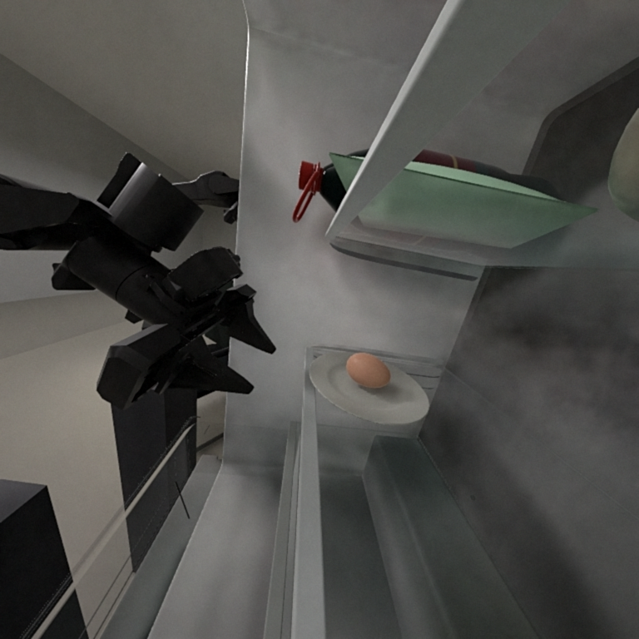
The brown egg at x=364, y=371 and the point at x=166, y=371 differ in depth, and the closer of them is the point at x=166, y=371.
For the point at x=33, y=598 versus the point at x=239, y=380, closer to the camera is the point at x=239, y=380.
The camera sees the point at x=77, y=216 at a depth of 0.161m.
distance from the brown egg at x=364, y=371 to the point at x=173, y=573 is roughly 0.460m
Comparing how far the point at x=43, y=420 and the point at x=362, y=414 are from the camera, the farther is the point at x=43, y=420.
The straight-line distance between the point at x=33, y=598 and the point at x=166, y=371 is 0.508m.
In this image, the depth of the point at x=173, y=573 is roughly 0.315m.
